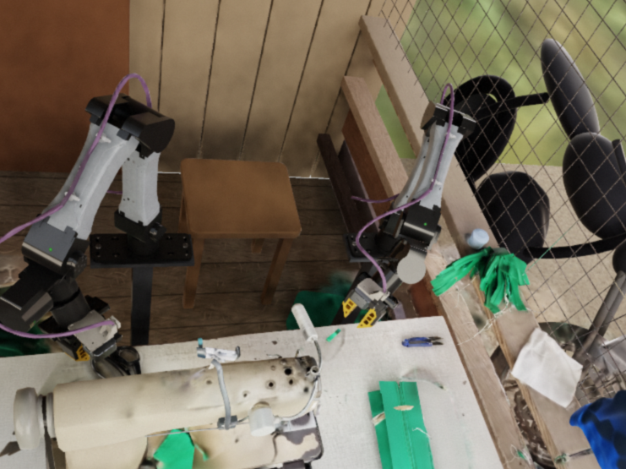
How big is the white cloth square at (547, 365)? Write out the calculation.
True span ~ 14.8 cm
Endpoints: (521, 349), (576, 383)
Span in pixels = sqrt((576 - 521)**2 + (383 - 349)**2) = 65 px
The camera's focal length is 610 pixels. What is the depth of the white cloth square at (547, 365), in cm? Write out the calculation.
Depth = focal length * true span / span in pixels = 610 * 14.8 / 65 = 138.9 cm
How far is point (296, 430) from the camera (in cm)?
123.2
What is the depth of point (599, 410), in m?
1.224
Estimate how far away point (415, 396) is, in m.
1.317
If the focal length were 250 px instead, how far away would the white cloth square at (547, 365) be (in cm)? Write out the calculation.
Depth = focal length * true span / span in pixels = 250 * 14.8 / 65 = 56.9 cm
